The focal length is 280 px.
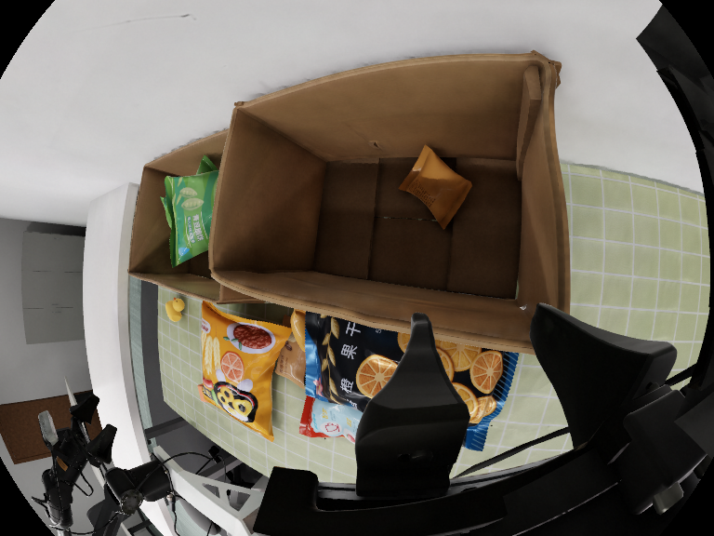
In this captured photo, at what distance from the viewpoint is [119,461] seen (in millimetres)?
719

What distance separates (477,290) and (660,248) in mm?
270

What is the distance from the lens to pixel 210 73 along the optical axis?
184mm

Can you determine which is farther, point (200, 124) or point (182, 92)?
point (200, 124)

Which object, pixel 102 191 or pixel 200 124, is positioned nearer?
pixel 200 124

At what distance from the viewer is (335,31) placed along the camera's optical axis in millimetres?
142

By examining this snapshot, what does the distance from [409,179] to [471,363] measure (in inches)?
8.48

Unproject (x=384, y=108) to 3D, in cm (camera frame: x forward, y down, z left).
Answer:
(21.9, -14.2, -2.4)

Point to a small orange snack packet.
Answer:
(438,181)

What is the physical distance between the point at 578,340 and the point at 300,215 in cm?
32.4

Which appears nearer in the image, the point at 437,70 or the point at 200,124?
the point at 437,70

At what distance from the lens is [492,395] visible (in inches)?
8.56

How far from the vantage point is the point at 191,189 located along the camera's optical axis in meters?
0.32

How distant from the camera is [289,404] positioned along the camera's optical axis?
1.346 feet

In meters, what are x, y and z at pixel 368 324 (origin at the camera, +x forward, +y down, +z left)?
(0.164, 0.034, -0.007)

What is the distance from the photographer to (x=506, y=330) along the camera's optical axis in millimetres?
155

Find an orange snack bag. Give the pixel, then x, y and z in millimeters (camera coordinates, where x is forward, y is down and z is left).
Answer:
[233,381], at (351, 164, 177)

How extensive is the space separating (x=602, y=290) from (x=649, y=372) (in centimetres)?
28.4

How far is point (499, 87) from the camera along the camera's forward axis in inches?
6.18
